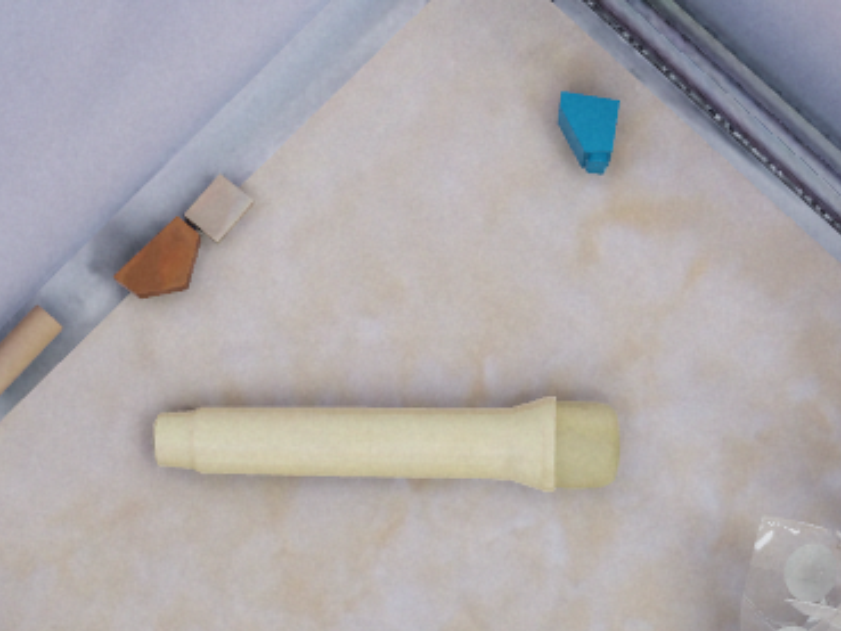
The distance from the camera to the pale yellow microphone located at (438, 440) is 1.2 meters.
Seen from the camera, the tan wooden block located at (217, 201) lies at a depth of 1.2 meters.
